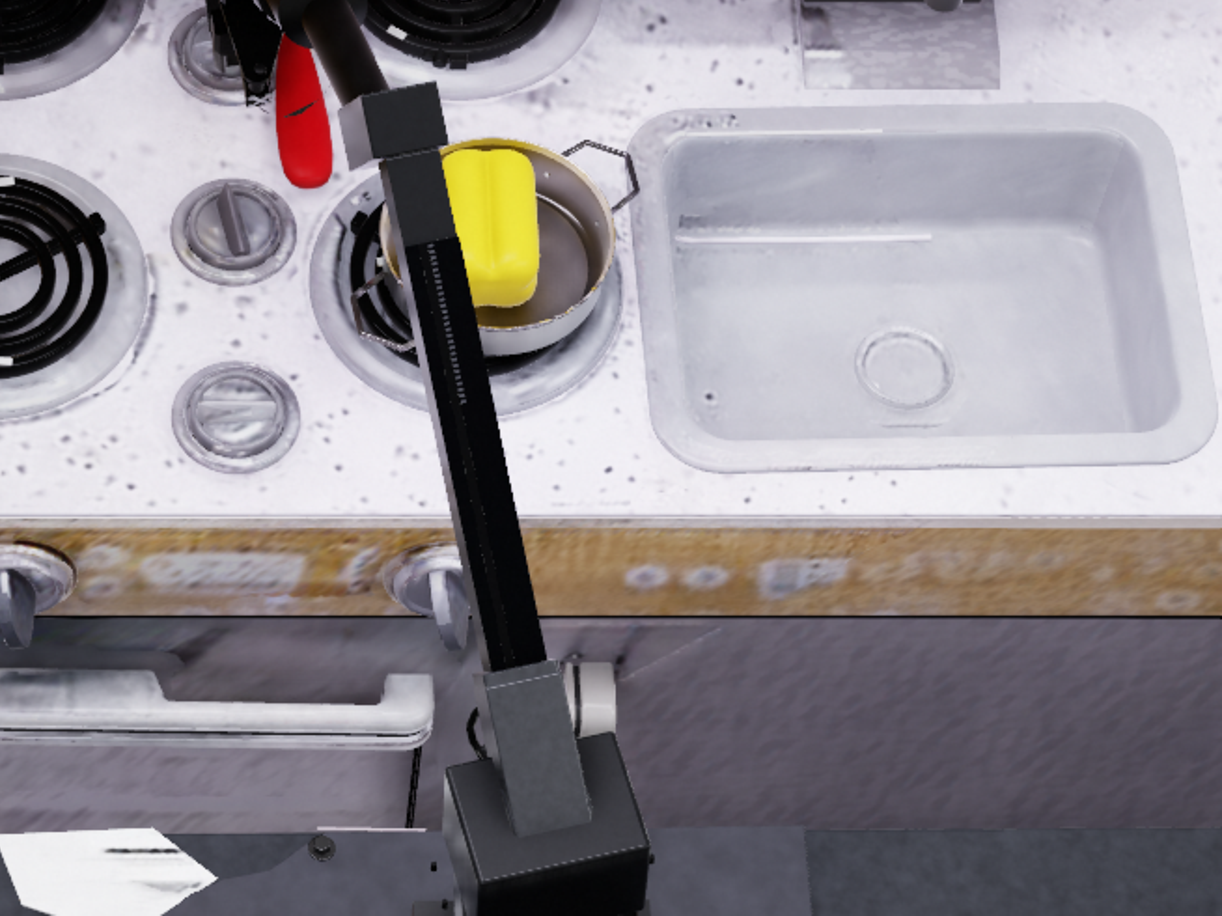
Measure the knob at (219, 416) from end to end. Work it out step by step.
Actual size: about 5.4 cm
Opposite edges: (172, 416), (299, 416)
Size in pixels = 299 - 172 = 127 px
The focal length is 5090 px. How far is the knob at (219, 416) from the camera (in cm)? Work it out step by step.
Distance from the camera = focal length * actual size / size in pixels = 5090 * 5.4 / 127 = 216.4 cm
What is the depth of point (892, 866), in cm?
205.3
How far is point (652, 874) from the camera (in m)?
2.043
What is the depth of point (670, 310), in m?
2.197
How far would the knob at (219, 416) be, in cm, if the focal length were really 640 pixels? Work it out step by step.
Distance from the camera = focal length * actual size / size in pixels = 640 * 5.4 / 127 = 27.2 cm
